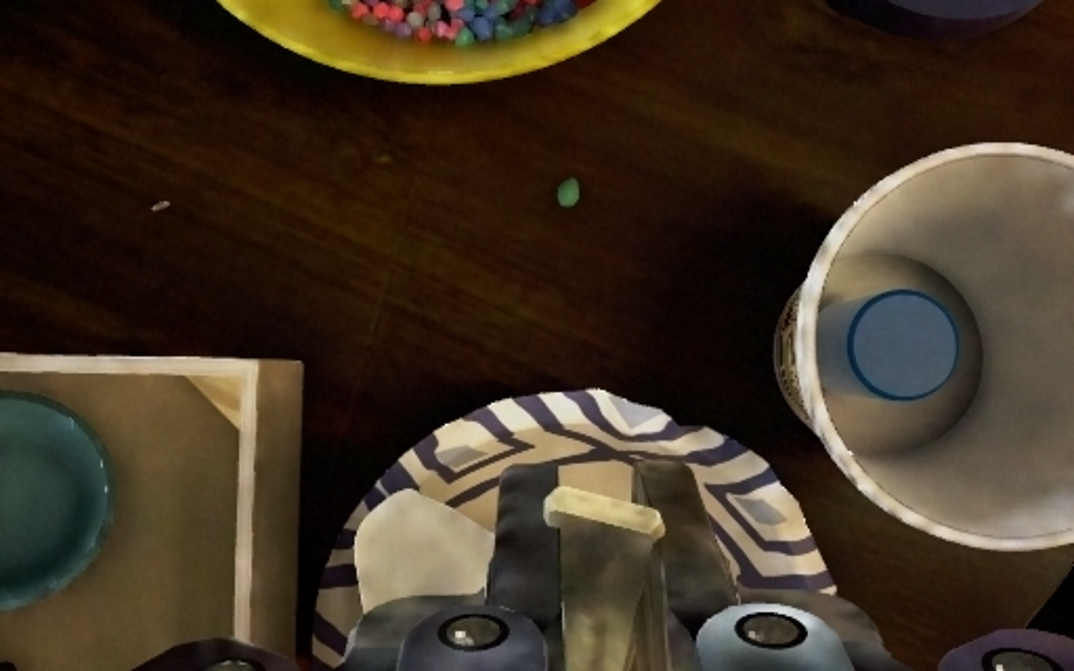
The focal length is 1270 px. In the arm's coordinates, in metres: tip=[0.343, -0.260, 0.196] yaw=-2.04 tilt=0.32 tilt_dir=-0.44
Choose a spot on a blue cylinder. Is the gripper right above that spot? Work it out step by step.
Blue cylinder: pixel (869, 363)
Going straight down, the gripper lands at: (566, 436)
Gap right in the image ≈ 0.075 m
Gap up in the image ≈ 0.021 m
Image right, in the arm's axes = (cos(yaw), sin(yaw)) = (cos(-2.04), sin(-2.04)) = (-0.452, -0.892)
Image up, in the arm's axes = (-sin(yaw), cos(yaw)) = (0.892, -0.452)
Move = gap right · image right + gap up · image up = 0.075 · (-0.452, -0.892) + 0.021 · (0.892, -0.452) = (-0.015, -0.076) m
Goal = tip + move = (0.343, -0.260) + (-0.015, -0.076) = (0.328, -0.336) m
Distance to move = √((-0.015)² + (-0.076)²) = 0.077 m
Lined up (within 0.02 m)? 0.077 ≥ 0.02, so no
